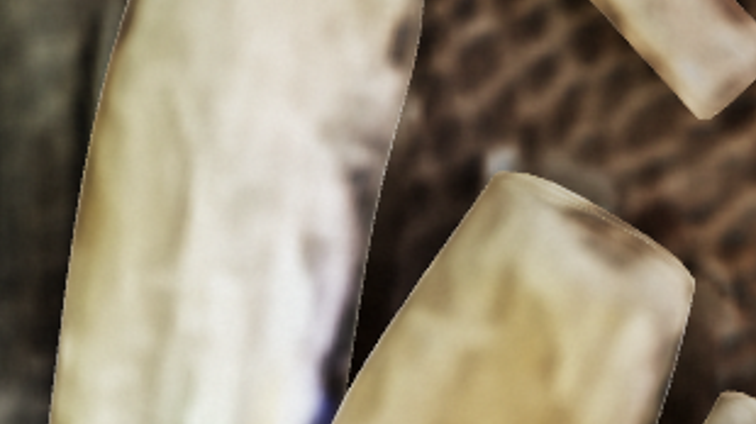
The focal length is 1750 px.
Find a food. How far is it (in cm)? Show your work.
Position in the image: (210, 227)
Opposite edges: (78, 210), (365, 270)
Apparent span = √((365 - 78)² + (270 - 210)²) = 293 px
Real span ≈ 3.5 cm
Depth = focal length × real span / apparent span = 1750 × 3.5 / 293 = 20.9 cm
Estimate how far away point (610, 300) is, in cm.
19.3
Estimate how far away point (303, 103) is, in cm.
20.4
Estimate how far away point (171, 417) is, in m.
0.207
